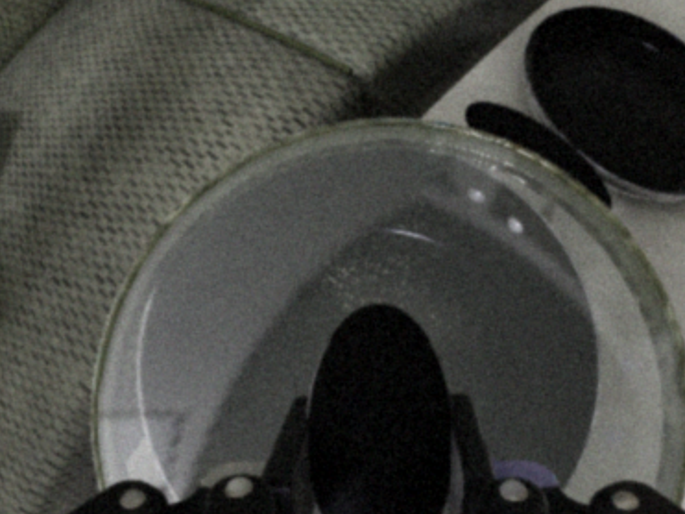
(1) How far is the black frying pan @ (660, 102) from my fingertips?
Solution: around 40.8 cm
